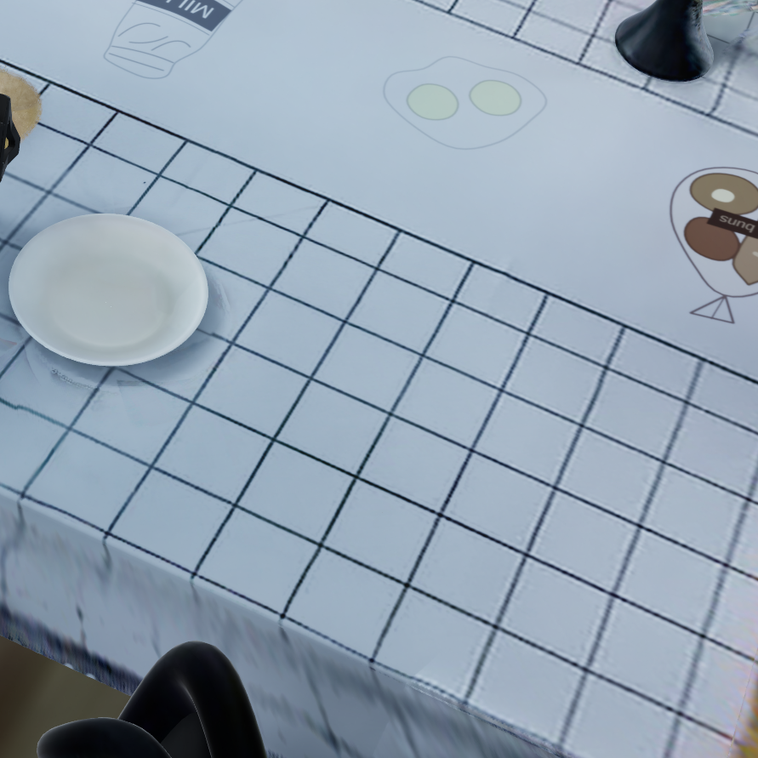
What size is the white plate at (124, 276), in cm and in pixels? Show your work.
Real span ≈ 15.7 cm
Edges: (8, 289), (208, 289)
Span in pixels = 208 - 8 = 200 px
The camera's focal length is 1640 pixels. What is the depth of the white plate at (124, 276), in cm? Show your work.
Depth = focal length * real span / span in pixels = 1640 * 15.7 / 200 = 128.7 cm
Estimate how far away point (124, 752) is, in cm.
71.4
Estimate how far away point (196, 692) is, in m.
0.872
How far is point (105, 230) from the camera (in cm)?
134.4
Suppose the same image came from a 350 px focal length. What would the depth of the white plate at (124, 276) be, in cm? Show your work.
Depth = focal length * real span / span in pixels = 350 * 15.7 / 200 = 27.5 cm
